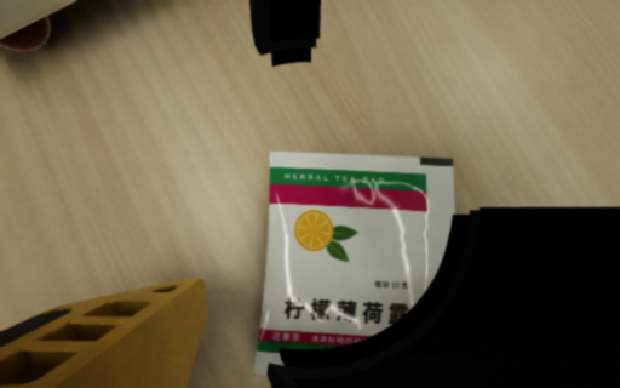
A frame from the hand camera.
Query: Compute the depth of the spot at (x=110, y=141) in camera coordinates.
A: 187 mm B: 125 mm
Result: B
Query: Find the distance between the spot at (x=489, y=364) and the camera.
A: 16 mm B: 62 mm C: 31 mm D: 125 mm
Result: A
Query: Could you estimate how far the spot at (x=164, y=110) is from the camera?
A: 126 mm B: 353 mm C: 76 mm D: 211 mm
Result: A
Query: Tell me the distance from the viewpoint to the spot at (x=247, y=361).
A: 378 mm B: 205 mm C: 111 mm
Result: C
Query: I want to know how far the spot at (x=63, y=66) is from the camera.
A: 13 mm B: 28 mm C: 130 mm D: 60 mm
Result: C
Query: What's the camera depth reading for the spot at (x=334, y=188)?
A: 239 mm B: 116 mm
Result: B
